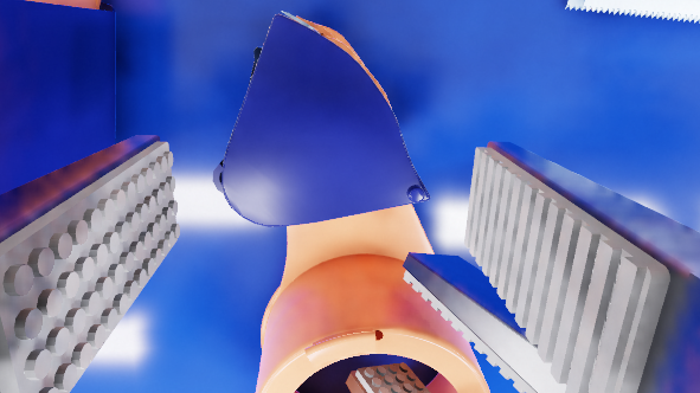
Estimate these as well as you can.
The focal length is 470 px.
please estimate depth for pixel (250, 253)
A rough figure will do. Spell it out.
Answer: Seventeen centimetres
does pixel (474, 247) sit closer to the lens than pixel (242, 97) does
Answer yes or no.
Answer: Yes
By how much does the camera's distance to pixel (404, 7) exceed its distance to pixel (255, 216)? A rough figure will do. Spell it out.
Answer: Four centimetres
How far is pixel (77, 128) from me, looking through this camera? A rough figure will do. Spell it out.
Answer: Thirteen centimetres
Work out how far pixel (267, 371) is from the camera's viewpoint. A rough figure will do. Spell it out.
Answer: Fourteen centimetres
